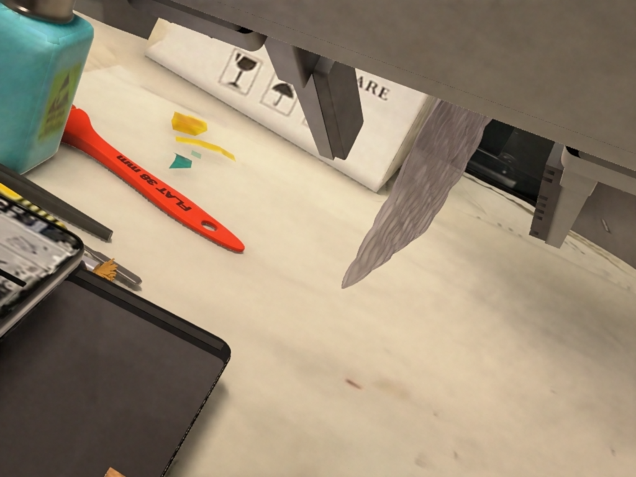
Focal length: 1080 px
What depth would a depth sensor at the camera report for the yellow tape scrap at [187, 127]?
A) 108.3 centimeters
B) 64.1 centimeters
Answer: B) 64.1 centimeters
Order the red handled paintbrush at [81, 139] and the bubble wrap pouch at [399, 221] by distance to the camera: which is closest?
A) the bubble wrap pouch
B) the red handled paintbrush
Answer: A) the bubble wrap pouch
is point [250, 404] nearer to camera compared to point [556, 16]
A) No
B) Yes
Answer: A) No
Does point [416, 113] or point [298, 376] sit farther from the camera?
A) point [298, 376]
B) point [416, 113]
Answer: B) point [416, 113]
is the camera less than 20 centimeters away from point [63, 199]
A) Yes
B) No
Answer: B) No
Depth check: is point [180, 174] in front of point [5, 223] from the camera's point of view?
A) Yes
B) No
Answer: B) No
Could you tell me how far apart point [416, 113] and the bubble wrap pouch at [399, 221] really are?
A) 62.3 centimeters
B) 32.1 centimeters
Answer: B) 32.1 centimeters
